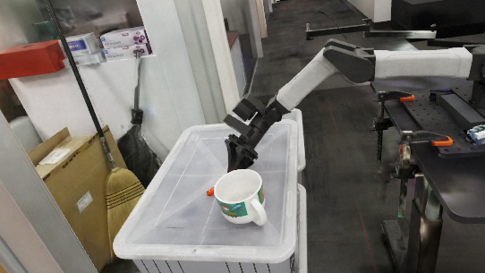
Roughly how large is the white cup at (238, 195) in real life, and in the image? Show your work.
Physical size ≈ 13.4 cm
Opposite edges: (237, 170), (241, 223)
Size in the image = √((241 − 237)² + (223 − 170)²) = 53 px
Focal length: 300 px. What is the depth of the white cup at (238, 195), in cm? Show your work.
Distance = focal length × physical size ÷ size in the image = 300 × 13.4 ÷ 53 = 75.8 cm
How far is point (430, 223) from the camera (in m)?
0.84
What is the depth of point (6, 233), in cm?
47.4
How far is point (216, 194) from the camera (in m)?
0.73
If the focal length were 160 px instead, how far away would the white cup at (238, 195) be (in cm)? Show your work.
Distance = focal length × physical size ÷ size in the image = 160 × 13.4 ÷ 53 = 40.5 cm
